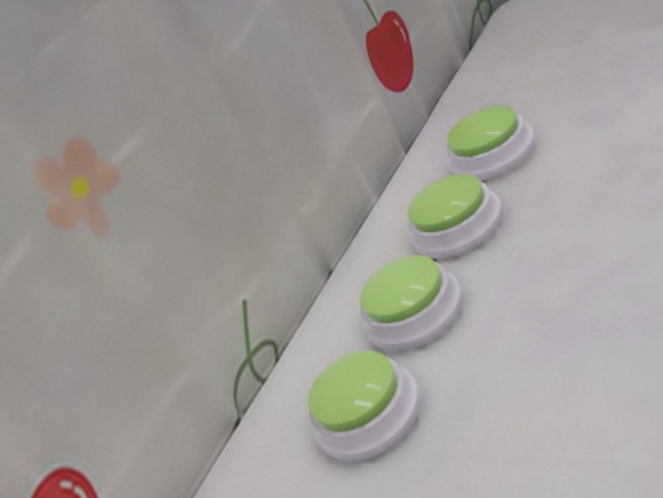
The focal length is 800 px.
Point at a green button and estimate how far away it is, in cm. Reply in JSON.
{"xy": [455, 224], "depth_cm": 69.1}
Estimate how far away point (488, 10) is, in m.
1.062
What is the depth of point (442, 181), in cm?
72.3
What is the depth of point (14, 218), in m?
0.531
